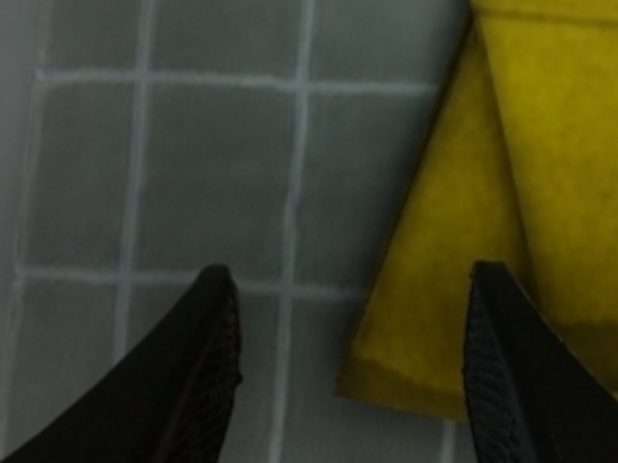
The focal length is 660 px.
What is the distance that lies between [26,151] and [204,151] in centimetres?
4.6

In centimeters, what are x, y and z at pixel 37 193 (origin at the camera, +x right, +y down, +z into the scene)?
(-6.5, -1.0, 17.1)

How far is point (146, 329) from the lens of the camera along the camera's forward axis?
16.6cm

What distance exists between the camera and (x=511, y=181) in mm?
127

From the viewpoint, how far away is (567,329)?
0.125m

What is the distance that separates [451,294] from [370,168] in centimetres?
3.4

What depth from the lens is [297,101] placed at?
0.154 meters

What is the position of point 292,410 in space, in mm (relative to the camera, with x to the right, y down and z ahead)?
(-3, 40, 159)

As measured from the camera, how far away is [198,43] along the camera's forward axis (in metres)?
0.158

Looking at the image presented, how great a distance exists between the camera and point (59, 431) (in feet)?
0.276

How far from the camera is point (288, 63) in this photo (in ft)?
0.506

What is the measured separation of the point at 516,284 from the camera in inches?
4.22

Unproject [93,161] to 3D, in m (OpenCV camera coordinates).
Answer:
(-0.050, -0.018, 0.165)

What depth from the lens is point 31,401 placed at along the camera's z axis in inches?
6.86

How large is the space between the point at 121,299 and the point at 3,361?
0.113ft
